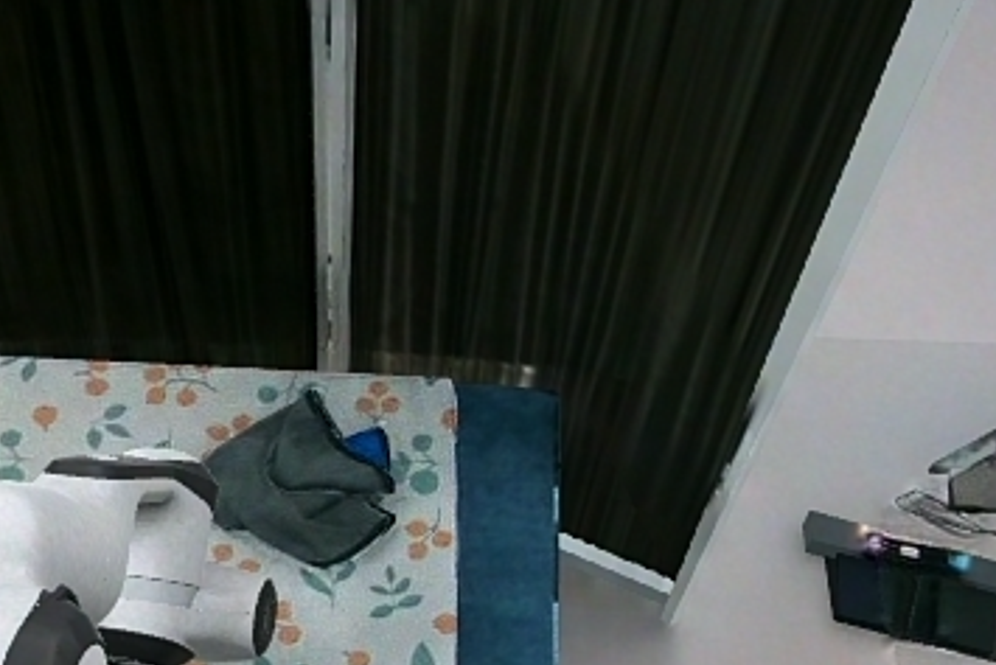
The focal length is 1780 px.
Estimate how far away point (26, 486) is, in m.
1.19
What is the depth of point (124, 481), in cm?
133.6
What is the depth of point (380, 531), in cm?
189.6
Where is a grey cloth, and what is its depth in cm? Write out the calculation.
Pixel: (321, 475)
Endpoints: (230, 438), (389, 528)
Size in the image = √((389 − 230)² + (528 − 438)²) = 183 px
True size ≈ 20.1 cm
Depth = focal length × true size ÷ size in the image = 1780 × 20.1 ÷ 183 = 195.5 cm
